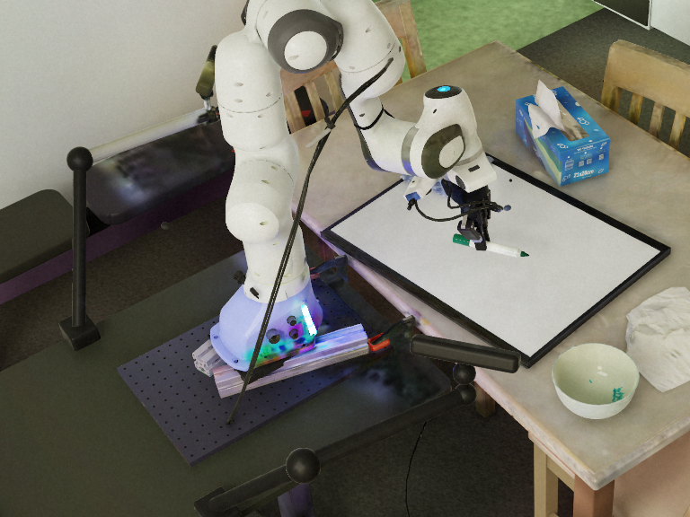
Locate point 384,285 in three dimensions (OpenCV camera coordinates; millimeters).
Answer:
(81, 56, 2506)

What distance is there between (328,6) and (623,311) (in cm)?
86.2

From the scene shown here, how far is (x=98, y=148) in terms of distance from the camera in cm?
255.3

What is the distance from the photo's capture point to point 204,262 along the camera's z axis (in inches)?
148.98

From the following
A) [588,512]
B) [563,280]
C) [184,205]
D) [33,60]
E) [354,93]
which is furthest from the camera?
[184,205]

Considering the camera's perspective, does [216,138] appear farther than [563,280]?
Yes

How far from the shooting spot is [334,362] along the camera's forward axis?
2.370 m

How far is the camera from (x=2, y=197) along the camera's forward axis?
11.707 ft

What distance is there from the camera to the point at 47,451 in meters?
2.294

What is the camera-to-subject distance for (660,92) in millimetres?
2810

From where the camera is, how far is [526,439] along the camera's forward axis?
314.0 cm

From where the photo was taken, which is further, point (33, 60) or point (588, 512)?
point (33, 60)

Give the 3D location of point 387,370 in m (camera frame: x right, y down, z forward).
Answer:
(0.082, 0.215, 2.364)

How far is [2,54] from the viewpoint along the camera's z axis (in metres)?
3.333

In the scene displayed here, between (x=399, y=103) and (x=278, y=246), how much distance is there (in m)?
0.906

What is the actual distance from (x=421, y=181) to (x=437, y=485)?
40.01 inches

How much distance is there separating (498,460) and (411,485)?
0.231 m
